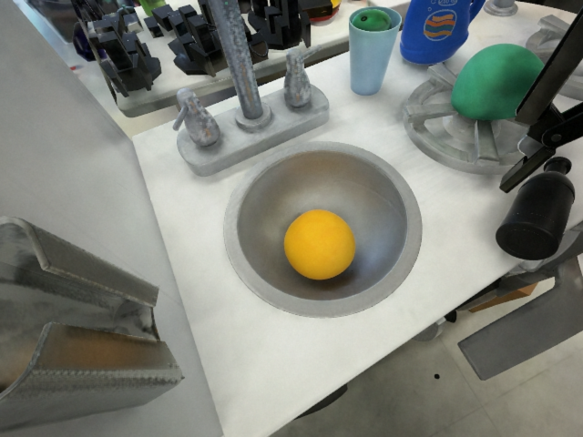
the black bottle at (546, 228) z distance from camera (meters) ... 0.15
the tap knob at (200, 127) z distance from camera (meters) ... 0.23
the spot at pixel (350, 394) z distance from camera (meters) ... 0.88
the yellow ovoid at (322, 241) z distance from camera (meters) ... 0.21
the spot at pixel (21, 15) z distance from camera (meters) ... 0.19
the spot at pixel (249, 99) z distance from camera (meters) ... 0.24
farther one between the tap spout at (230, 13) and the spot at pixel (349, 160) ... spot at pixel (349, 160)
